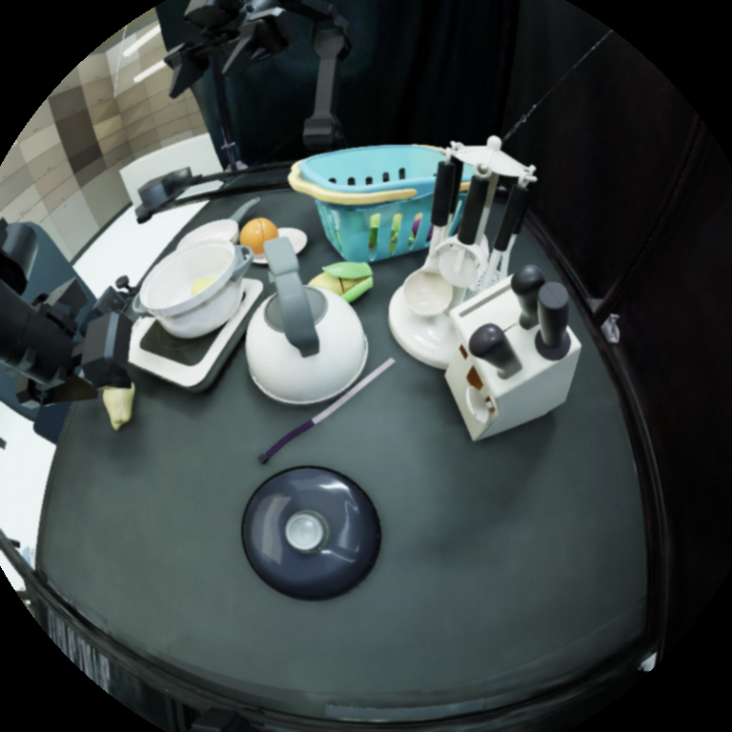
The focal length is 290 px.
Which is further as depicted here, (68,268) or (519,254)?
(68,268)

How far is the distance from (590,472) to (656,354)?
164 mm

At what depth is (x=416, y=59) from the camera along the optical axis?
0.405 metres

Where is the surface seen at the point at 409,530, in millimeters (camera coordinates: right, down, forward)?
(35, 133, 204)

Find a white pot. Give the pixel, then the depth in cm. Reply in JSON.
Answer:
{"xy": [161, 284], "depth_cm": 27.0}

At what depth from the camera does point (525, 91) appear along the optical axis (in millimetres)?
359

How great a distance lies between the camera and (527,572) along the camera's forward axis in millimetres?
174

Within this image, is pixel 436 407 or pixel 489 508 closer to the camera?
pixel 489 508

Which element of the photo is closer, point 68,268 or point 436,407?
point 436,407

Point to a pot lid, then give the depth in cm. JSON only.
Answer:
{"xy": [290, 529], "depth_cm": 18.0}

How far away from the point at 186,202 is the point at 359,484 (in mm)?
792

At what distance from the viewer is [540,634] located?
0.137m

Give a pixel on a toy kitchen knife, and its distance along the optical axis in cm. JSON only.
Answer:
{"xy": [531, 277], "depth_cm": 11.2}

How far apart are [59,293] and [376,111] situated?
79.0 cm

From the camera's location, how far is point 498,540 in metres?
0.194

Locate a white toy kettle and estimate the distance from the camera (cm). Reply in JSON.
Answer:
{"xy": [331, 348], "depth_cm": 23.7}

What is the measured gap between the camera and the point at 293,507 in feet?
0.662

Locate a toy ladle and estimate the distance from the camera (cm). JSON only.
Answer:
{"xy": [431, 295], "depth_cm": 29.2}

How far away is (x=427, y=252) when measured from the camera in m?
0.406

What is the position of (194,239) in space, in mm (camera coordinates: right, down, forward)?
(-314, -232, 428)

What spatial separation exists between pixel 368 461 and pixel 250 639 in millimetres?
194

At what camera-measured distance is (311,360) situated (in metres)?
0.232
